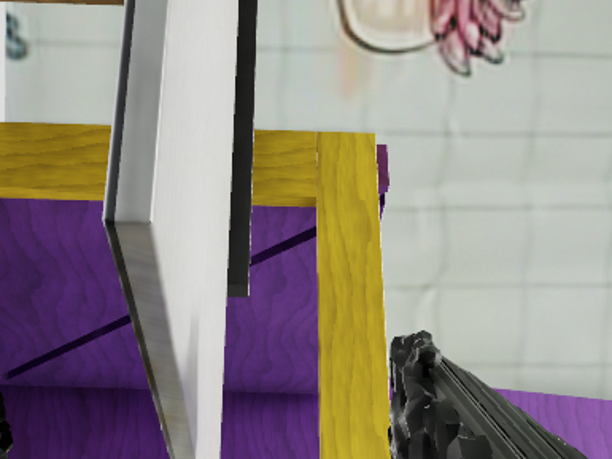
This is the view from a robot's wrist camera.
In the real scene, the thin rectangular panel located at (164, 64) and the surface at (48, 246) are separated by 253 mm, point to point.
Of the thin rectangular panel located at (164, 64) and the surface at (48, 246), the lower depth value goes to the thin rectangular panel located at (164, 64).
The image puts the surface at (364, 312) at a depth of 237 mm.
From the camera's viewpoint, the farther of the surface at (97, 293) and the surface at (415, 359) is the surface at (97, 293).
The real-world distance between the surface at (29, 308) and the surface at (97, 293) is approximately 28 mm.
